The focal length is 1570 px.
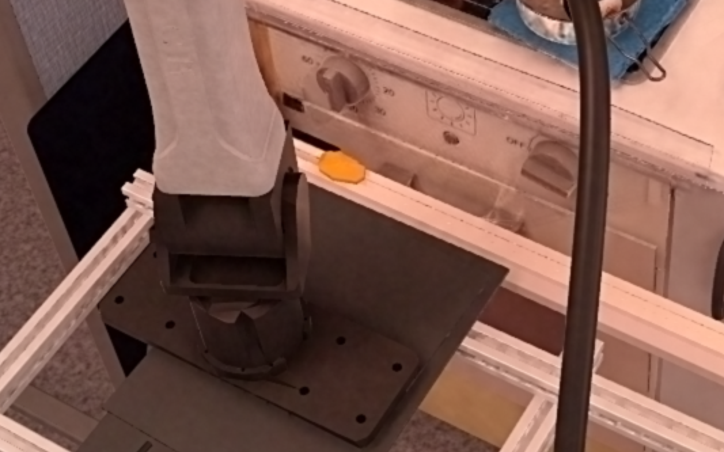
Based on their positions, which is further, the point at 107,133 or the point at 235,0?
the point at 107,133

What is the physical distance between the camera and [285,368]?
3.112 ft

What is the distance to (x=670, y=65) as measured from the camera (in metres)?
1.090

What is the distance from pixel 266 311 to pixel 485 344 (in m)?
0.146

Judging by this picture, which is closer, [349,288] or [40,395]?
[349,288]

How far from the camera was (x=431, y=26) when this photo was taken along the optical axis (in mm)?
1137

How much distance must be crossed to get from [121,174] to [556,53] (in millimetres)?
407

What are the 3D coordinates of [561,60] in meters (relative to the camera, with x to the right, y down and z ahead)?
(0.140, -0.116, 1.093)

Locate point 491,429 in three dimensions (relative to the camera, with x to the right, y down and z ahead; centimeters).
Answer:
(13.3, 20.9, 162.8)

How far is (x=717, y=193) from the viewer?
1.055m

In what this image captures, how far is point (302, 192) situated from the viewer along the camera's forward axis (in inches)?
35.06

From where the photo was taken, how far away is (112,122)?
1.272 metres

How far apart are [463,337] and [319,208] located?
0.455 feet

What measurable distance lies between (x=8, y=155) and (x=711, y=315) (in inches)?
42.44

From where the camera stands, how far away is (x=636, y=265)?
1.165 metres

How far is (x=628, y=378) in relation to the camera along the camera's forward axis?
4.229ft

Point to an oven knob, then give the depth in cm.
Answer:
[353, 82], 117.8 cm
